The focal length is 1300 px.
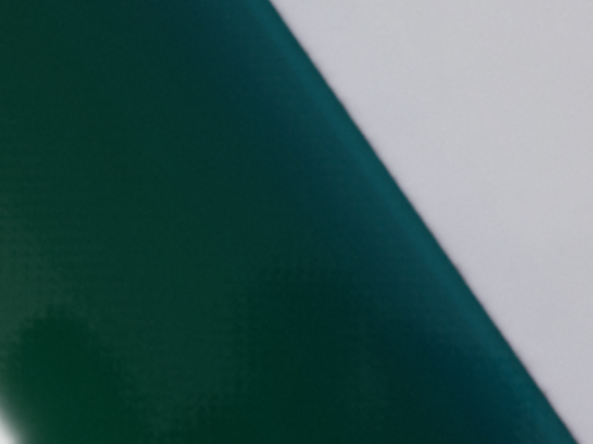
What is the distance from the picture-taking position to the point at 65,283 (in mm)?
171

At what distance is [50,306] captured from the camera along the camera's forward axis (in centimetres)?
17.1

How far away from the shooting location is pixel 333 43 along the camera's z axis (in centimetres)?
16.5

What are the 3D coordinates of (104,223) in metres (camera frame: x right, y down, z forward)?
(-0.025, 0.000, 0.171)

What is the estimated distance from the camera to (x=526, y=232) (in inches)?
6.54

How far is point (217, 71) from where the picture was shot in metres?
0.169

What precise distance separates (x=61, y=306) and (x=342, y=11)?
0.053 metres

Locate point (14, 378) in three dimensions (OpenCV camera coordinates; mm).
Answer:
(-38, 21, 172)

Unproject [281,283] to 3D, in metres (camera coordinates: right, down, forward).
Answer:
(-0.002, 0.008, 0.171)

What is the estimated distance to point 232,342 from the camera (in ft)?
0.562

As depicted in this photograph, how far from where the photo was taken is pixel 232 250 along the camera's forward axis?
171mm

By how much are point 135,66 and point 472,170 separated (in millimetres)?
45

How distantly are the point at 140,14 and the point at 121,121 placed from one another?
0.014 meters

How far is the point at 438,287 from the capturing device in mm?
171

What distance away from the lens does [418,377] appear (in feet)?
0.563

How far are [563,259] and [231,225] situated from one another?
42 mm

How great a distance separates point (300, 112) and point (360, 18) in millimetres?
14
